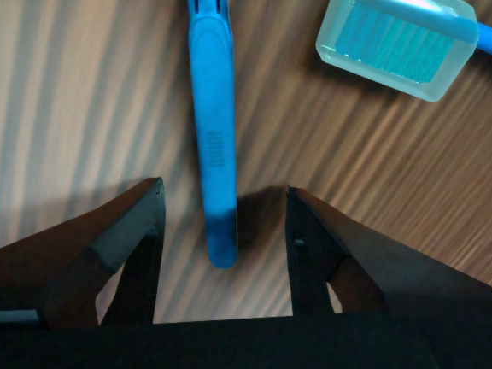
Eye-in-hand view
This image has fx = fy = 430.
left/right distance from the fingertips to the point at (309, 39)
Use meters. -> right by 0.024 m
Are my finger tips less than 0.03 m off from the point at (32, 203)? Answer yes or no. -> no
I need the distance between the fingertips and the point at (322, 176). Use meters. -> 0.033 m
To line the tool tip up with the point at (309, 39), do you move up or down in the image? -> up
Along the direction of approach, how far does the point at (309, 39) lie ahead of the tips, in meters? -> 0.009 m
